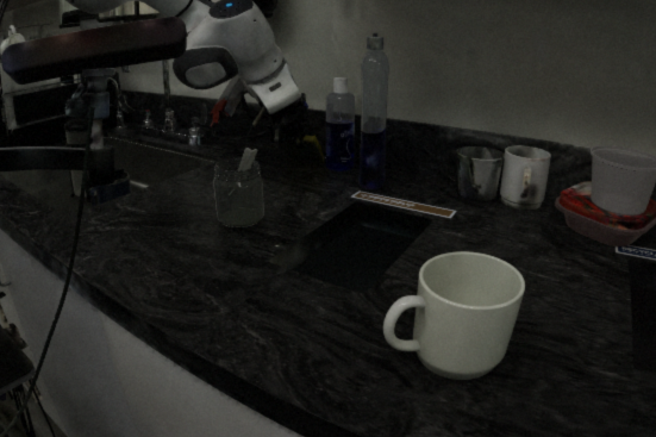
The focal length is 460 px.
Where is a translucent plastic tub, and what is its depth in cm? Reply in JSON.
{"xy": [614, 185], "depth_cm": 54.1}
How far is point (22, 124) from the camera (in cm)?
109.0
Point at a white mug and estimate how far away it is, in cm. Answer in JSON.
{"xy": [445, 334], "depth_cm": 33.8}
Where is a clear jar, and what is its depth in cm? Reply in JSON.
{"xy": [242, 189], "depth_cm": 64.3}
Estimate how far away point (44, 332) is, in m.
0.759
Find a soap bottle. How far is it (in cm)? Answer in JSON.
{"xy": [335, 131], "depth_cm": 88.2}
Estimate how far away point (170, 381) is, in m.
0.467
